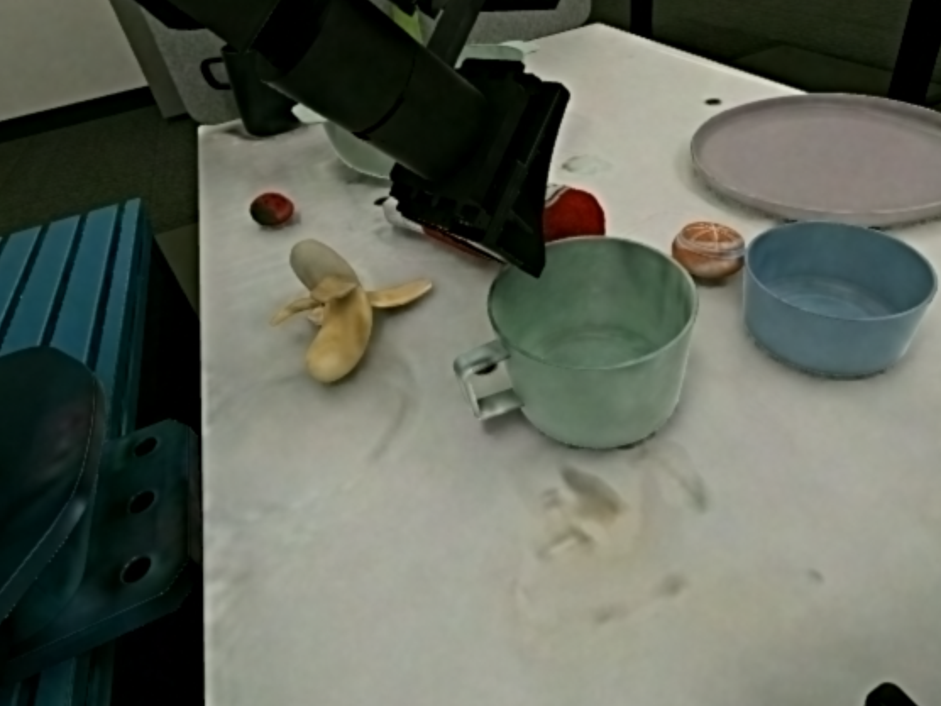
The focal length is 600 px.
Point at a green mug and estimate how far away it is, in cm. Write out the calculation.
Location: (591, 359)
Opposite edges: (550, 436), (606, 235)
Apparent size = sqrt((606 - 550)^2 + (436 - 235)^2) = 209 px
Real size ≈ 14.1 cm
Distance from the camera = focal length * real size / apparent size = 600 * 14.1 / 209 = 40.5 cm
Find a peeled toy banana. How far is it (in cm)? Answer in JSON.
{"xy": [337, 336], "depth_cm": 44.6}
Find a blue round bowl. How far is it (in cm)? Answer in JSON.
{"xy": [860, 292], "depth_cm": 45.0}
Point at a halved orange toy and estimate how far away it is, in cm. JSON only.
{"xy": [711, 256], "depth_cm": 46.9}
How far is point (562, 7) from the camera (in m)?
1.13
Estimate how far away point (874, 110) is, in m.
0.69
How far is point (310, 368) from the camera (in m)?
0.43
